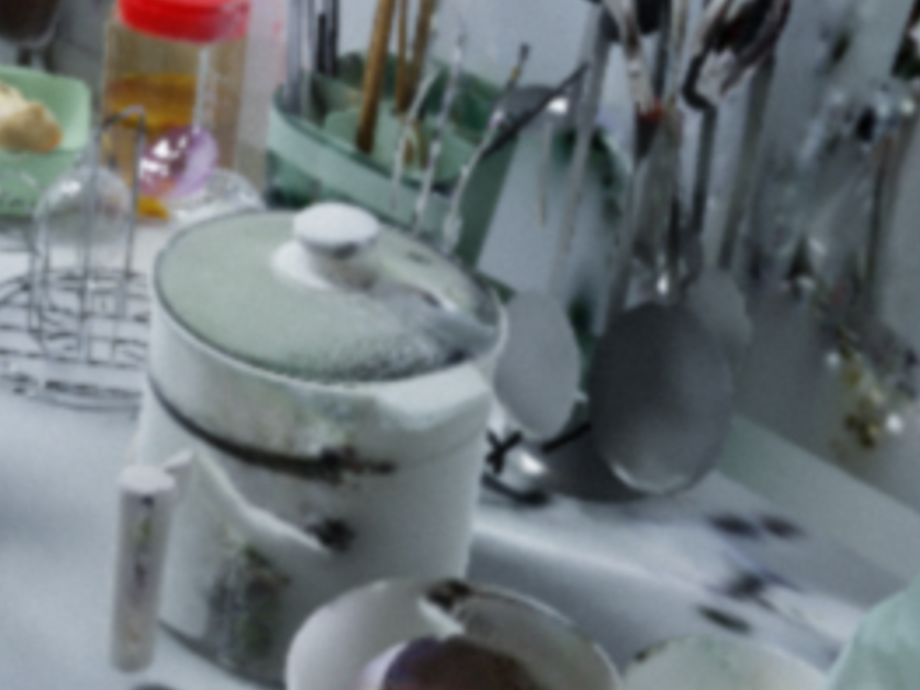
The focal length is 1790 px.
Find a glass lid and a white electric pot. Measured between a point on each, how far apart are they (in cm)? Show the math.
Glass lid: pixel (355, 320), depth ≈ 78.8 cm
White electric pot: pixel (183, 502), depth ≈ 81.5 cm
Offset in the image plane ≈ 11.4 cm
Depth offset = 81.5 − 78.8 = 2.7 cm
Straight-line distance = √(offset in the image plane² + depth offset²) = √(11.4² + 2.7²) = 11.7 cm
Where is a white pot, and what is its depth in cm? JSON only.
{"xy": [229, 397], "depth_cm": 77.5}
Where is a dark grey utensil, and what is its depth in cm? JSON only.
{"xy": [669, 439], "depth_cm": 95.2}
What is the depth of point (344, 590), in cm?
81.3
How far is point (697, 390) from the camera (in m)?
0.937
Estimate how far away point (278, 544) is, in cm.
79.9
